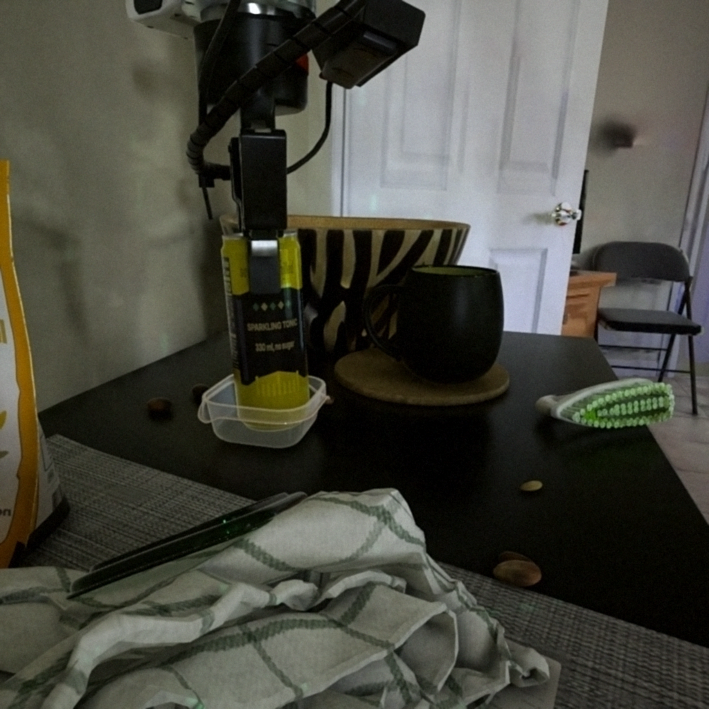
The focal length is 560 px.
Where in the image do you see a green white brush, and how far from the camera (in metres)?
(602, 406), 0.454 metres

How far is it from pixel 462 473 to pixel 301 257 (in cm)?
29.4

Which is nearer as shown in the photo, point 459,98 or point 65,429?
point 65,429

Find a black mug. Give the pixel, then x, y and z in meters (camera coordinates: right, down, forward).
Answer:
[439,330], at (0.076, -0.021, 0.497)

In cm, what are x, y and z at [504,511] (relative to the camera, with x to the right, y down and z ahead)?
(9.1, 9.6, 33.9)

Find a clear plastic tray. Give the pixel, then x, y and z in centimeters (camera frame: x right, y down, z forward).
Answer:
(232, 416), at (-8.7, 4.4, 39.7)

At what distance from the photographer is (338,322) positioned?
2.047 ft

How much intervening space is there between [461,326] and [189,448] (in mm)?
251

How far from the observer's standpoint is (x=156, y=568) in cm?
21.6

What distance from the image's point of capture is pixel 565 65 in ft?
4.71

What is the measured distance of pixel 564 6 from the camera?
138.1 centimetres

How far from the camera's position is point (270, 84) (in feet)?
1.14

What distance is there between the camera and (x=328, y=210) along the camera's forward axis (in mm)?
1133

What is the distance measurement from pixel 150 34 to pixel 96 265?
0.809 feet

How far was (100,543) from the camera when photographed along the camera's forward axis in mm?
294

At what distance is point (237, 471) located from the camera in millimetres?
379

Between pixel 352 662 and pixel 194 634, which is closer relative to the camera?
pixel 194 634

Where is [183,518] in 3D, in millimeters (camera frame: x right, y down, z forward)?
(-98, 94, 318)

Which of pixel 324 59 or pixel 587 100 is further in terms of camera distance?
pixel 587 100

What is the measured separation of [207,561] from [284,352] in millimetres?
224
